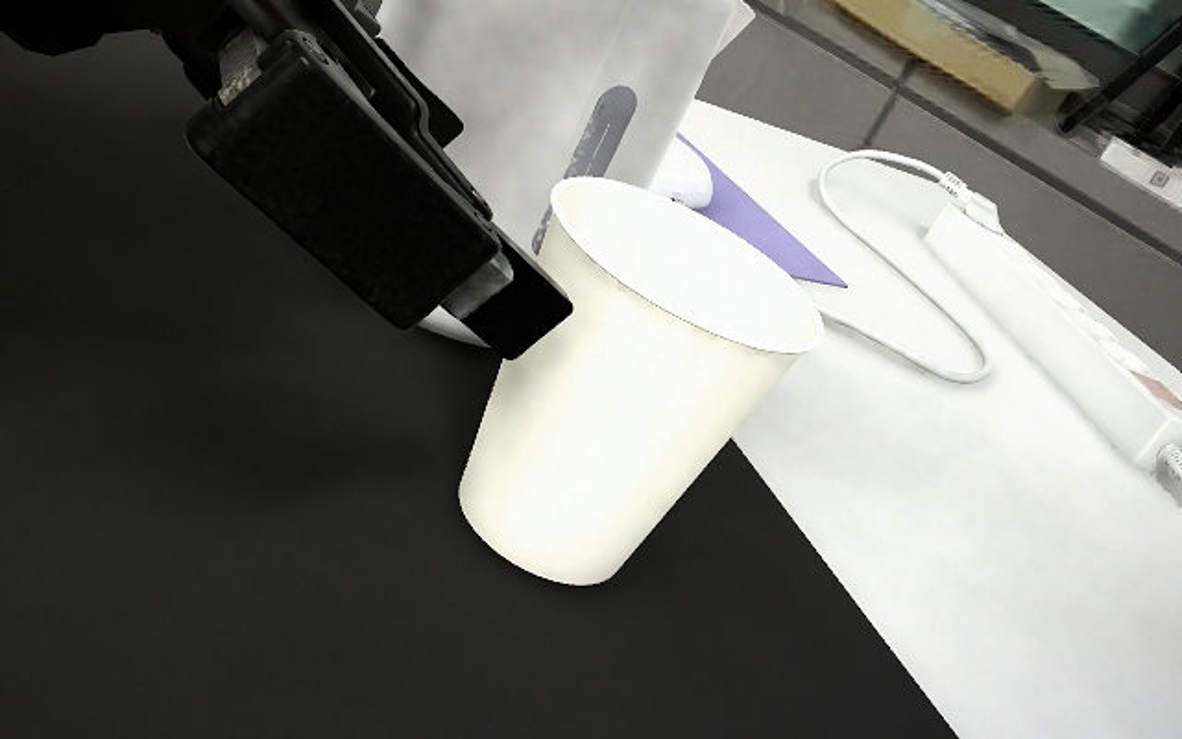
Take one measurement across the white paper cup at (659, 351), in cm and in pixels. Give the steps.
True size ≈ 12.6 cm
Edges: (587, 583), (702, 216)
Apparent size = √((702 - 587)² + (583 - 216)²) = 385 px
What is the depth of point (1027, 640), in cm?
52.5
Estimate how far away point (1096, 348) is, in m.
0.853
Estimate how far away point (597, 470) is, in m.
0.359
